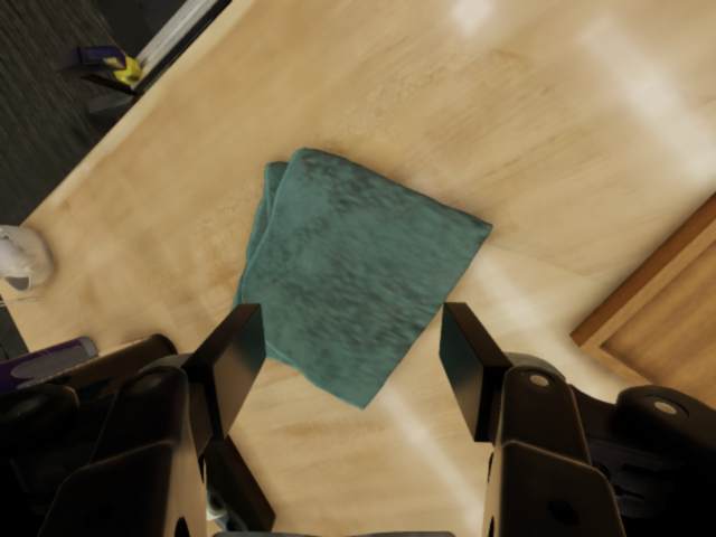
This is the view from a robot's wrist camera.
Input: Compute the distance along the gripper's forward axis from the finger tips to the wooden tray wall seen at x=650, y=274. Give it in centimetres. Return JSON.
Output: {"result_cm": 9.4}
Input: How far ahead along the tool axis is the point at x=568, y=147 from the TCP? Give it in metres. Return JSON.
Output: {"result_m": 0.139}
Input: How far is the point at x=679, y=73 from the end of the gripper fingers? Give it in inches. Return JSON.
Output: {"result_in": 10.6}
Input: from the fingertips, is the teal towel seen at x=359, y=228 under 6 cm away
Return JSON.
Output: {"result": false}
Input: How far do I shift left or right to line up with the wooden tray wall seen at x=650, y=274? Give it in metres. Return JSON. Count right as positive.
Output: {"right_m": 0.198}
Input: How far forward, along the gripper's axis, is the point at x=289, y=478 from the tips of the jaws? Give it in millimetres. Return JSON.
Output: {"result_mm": 181}
